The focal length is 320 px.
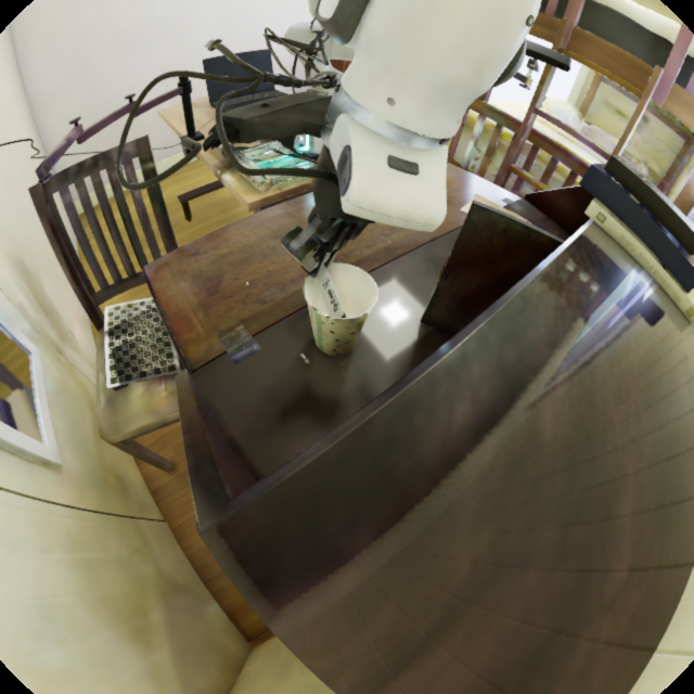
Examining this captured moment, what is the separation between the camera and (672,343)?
0.204 m

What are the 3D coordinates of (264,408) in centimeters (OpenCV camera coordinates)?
(-10.7, 7.9, 40.3)

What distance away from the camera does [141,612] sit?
0.438m

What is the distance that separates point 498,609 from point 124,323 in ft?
3.254

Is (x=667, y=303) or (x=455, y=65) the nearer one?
(x=455, y=65)

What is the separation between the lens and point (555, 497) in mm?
129

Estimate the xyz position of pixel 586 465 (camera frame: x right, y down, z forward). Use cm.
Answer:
(13.6, 6.7, 13.9)

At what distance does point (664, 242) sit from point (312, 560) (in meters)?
0.446

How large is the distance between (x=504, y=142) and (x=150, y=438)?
2.017 meters

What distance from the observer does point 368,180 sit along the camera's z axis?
0.163 meters

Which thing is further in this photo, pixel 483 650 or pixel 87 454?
pixel 87 454

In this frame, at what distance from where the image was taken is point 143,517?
793 millimetres

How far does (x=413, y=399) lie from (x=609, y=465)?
5.30 inches

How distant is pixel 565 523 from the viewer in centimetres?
12.2

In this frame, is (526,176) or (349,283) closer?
(349,283)

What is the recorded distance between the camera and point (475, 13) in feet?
0.274

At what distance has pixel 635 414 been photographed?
159mm

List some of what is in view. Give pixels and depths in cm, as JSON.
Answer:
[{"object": "chair", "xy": [158, 409], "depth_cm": 70.4}, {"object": "thick dark blue book", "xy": [684, 261], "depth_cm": 21.2}, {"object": "white marker", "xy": [338, 311], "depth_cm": 41.0}]
